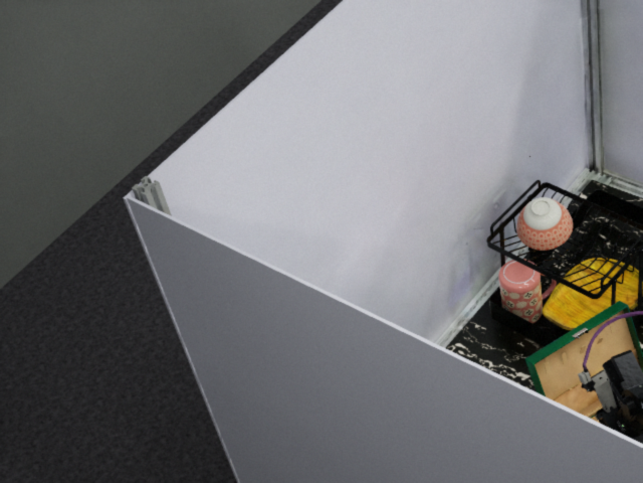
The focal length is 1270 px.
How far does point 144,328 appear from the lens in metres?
3.97

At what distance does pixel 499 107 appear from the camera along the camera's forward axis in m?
2.62

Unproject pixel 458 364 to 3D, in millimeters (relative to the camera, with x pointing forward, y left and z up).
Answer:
(1528, -165, -148)

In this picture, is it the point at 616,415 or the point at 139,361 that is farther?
the point at 139,361

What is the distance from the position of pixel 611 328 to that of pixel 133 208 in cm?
105.9

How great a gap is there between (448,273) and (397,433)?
970 mm

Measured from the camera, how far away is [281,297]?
171.8cm

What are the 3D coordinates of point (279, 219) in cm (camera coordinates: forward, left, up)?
(214.8, 7.0, 3.6)

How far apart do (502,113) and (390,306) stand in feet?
1.54

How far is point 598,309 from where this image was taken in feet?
8.84

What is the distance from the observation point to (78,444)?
3.70 m

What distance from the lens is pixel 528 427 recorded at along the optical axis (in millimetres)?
1518

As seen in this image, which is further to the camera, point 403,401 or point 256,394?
point 256,394

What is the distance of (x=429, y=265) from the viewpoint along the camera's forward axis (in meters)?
2.62

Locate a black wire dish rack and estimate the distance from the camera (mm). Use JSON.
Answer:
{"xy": [599, 200], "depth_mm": 2884}

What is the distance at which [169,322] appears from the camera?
3.97 m

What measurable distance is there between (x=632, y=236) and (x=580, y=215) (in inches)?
4.93

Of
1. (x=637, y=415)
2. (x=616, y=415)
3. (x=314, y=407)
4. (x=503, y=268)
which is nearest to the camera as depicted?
(x=314, y=407)
